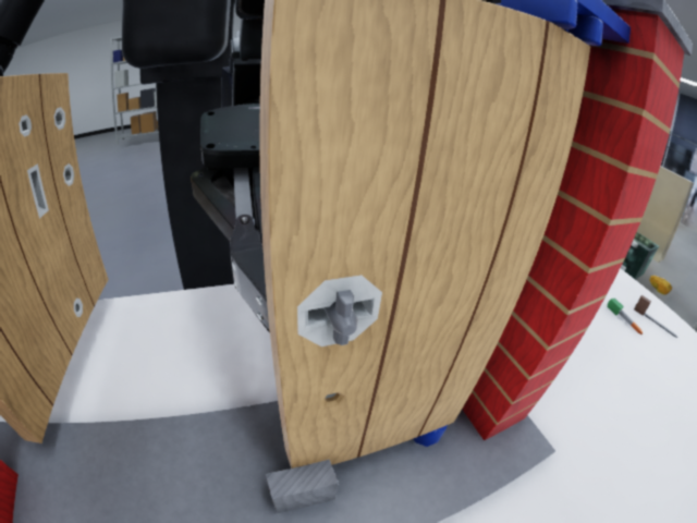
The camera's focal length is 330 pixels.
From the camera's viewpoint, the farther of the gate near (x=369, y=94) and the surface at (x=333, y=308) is the surface at (x=333, y=308).
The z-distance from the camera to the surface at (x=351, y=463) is 6.5 in.
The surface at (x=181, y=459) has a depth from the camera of 6.0 in.
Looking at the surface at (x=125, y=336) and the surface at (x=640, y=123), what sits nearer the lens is the surface at (x=640, y=123).
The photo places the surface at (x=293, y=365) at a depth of 3.8 in.
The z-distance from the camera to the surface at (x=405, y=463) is 6.6 in.
